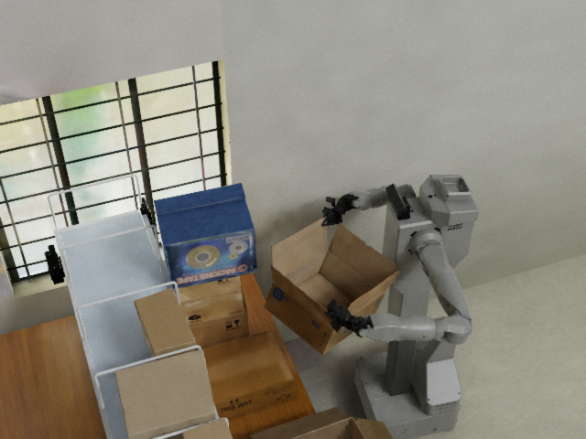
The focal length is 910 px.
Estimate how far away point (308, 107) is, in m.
4.563
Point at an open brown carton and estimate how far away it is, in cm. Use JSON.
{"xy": [362, 278], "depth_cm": 449.3}
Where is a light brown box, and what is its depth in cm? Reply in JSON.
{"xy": [223, 304], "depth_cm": 432.3}
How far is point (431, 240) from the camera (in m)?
4.239
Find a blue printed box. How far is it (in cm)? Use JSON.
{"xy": [203, 247], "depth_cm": 395.3}
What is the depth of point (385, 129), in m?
4.860
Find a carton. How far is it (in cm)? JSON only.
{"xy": [166, 330], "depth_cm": 362.8}
